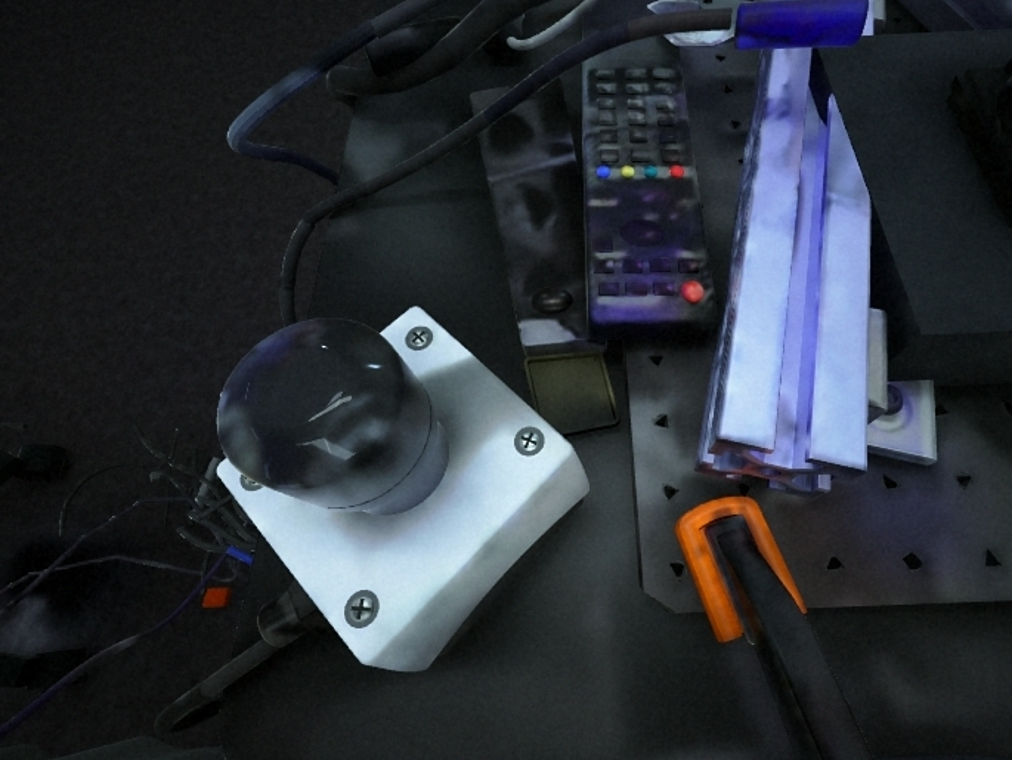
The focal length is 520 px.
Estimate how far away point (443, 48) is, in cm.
24.7
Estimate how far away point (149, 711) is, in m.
0.782
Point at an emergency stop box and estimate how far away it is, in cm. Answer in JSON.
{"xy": [396, 459], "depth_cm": 10.5}
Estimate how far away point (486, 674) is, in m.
0.168
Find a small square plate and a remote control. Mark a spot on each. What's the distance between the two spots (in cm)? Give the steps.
Small square plate: at (565, 405), depth ≈ 20.4 cm
Remote control: at (621, 101), depth ≈ 23.6 cm
Difference in the image plane ≈ 13.9 cm
Depth difference = 23.6 - 20.4 = 3.2 cm
Straight-line distance = √(difference in the image plane² + depth difference²) = √(13.9² + 3.2²) = 14.3 cm
